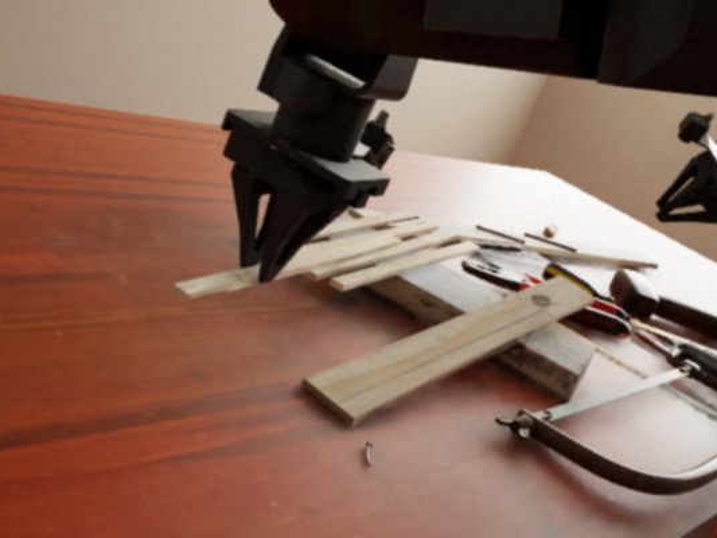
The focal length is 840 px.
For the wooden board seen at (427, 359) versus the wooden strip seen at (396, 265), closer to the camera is the wooden board.
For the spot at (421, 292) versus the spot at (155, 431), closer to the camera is the spot at (155, 431).
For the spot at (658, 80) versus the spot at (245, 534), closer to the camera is the spot at (658, 80).
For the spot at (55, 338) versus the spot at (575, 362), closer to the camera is the spot at (55, 338).
